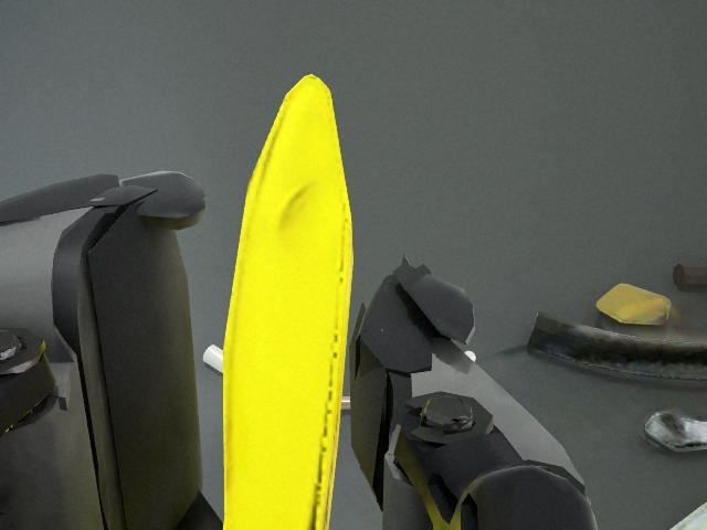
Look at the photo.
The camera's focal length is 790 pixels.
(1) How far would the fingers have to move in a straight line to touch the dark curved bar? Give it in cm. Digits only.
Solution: 19.1
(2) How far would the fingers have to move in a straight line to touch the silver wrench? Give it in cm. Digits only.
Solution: 19.2
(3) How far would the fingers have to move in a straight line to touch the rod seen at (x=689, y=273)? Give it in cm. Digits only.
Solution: 24.7
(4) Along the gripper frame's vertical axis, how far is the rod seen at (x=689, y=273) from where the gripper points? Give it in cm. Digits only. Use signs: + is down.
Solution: 7.7
